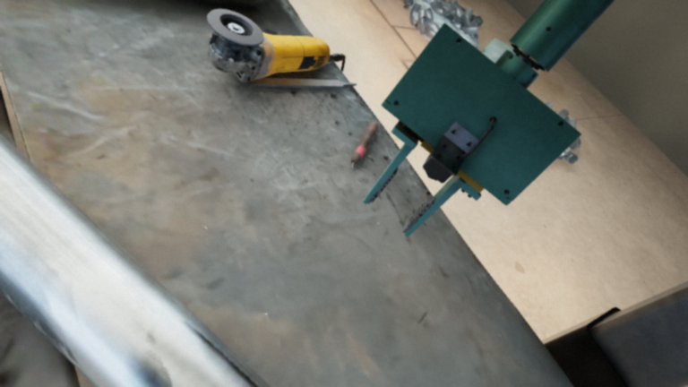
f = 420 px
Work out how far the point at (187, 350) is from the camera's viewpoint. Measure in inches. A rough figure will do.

~14 inches.

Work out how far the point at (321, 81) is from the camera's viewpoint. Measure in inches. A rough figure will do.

~34 inches.

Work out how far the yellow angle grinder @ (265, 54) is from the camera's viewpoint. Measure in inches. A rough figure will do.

~29 inches.

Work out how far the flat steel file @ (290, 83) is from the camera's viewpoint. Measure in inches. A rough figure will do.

~32 inches.

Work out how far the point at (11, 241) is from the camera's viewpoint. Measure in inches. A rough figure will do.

~14 inches.

